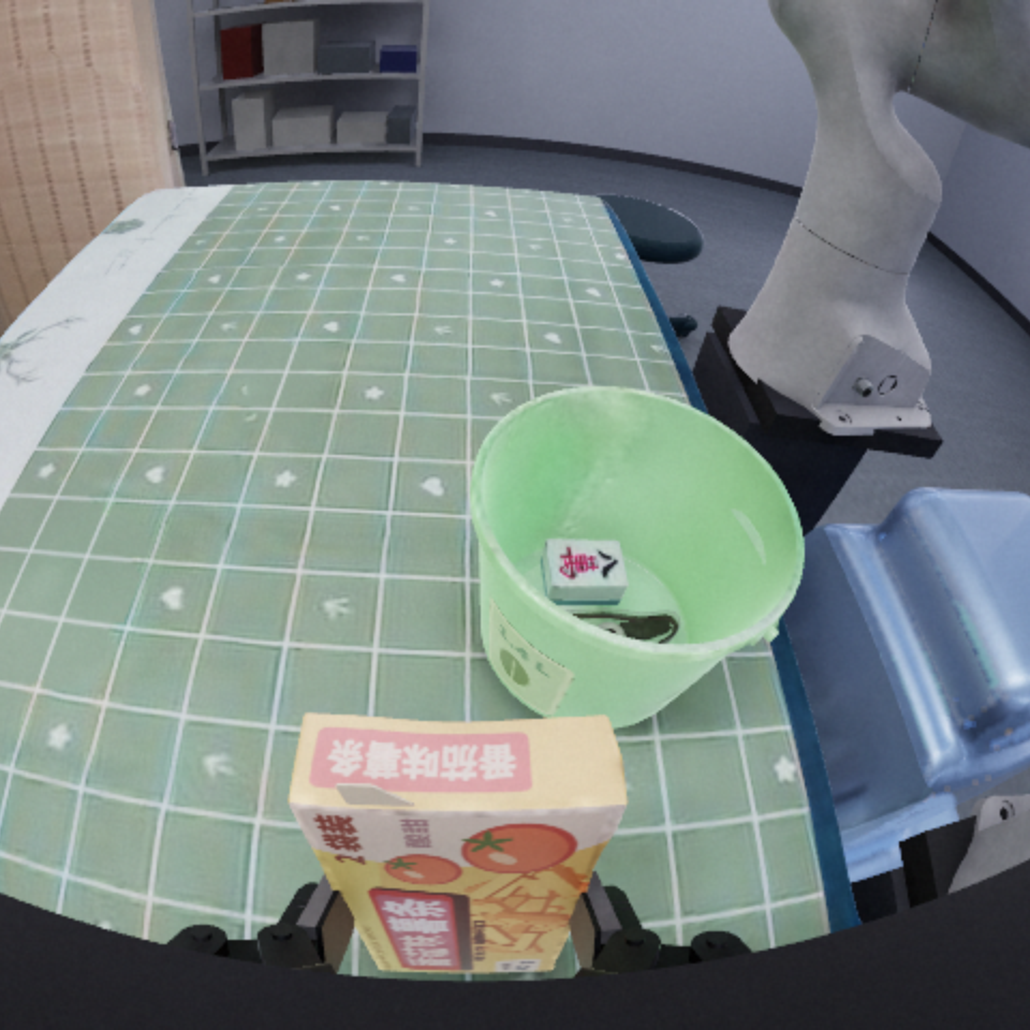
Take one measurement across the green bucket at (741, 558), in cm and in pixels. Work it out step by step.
True span: about 15.9 cm
Opposite edges: (625, 388), (653, 714)
Apparent span = sqrt((653 - 625)^2 + (714 - 388)^2) = 327 px
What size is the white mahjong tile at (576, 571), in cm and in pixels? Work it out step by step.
True span: about 4.8 cm
Opposite edges: (540, 571), (626, 571)
Apparent span = 626 - 540 = 86 px
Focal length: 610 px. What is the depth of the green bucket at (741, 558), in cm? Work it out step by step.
Distance from the camera = focal length * true span / apparent span = 610 * 15.9 / 327 = 29.7 cm
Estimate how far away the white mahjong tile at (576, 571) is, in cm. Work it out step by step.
Distance from the camera = focal length * true span / apparent span = 610 * 4.8 / 86 = 34.0 cm
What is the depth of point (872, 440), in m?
0.47
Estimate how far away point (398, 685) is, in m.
0.30
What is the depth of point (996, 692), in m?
0.30
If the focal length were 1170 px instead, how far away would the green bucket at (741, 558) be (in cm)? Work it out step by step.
Distance from the camera = focal length * true span / apparent span = 1170 * 15.9 / 327 = 56.9 cm
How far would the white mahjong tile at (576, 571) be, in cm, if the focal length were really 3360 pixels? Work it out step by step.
Distance from the camera = focal length * true span / apparent span = 3360 * 4.8 / 86 = 187.5 cm
